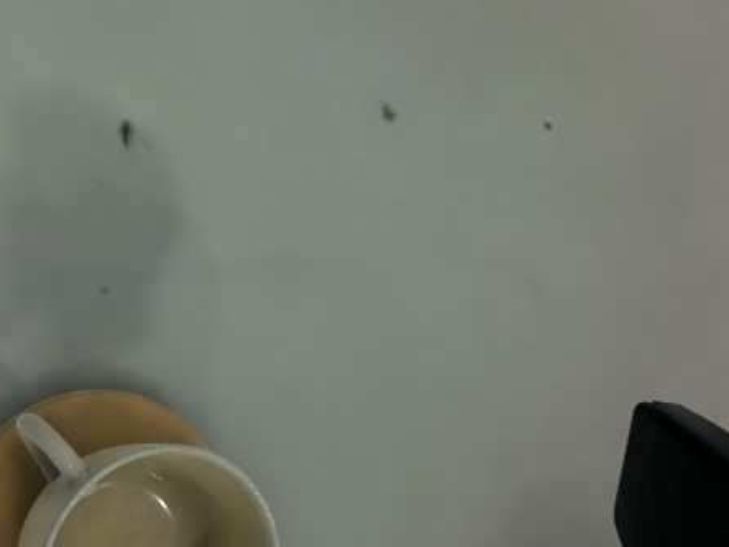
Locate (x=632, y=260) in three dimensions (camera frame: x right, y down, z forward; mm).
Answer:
(101, -5, 346)

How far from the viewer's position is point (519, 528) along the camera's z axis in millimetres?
302

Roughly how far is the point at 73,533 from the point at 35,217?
0.081 meters

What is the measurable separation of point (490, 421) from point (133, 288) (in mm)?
130

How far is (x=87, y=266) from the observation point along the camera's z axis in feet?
0.761

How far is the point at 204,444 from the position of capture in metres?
0.237

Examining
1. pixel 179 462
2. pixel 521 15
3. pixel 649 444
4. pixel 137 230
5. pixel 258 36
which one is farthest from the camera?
pixel 521 15

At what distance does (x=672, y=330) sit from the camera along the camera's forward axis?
0.354 meters

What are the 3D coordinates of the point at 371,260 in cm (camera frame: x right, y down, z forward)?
(0.2, -0.4, 28.2)

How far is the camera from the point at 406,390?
0.284m

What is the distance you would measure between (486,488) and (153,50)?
17.5 centimetres

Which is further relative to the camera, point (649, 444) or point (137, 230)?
point (137, 230)

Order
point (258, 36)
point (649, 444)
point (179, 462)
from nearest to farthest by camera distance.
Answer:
point (649, 444) < point (179, 462) < point (258, 36)

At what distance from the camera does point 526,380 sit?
1.020 ft

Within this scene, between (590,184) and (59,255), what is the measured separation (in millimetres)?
200

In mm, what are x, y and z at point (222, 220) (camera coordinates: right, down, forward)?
(-41, -15, 255)

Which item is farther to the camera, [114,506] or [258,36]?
[258,36]

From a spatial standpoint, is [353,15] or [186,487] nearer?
[186,487]

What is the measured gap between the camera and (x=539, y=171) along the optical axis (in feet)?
1.068

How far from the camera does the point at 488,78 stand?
12.51 inches

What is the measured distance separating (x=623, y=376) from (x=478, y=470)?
7.5 cm

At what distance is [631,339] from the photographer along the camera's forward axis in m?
0.341

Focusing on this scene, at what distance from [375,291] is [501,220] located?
0.059 m
